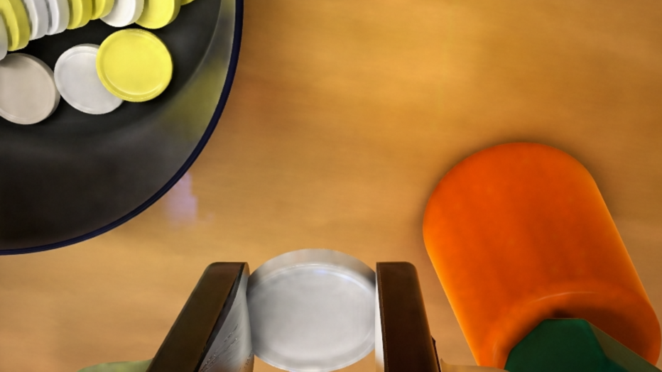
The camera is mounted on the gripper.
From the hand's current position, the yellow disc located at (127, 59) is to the left.
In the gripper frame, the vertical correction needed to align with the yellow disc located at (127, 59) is 1.2 inches up.
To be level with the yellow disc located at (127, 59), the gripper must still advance 4.9 inches.
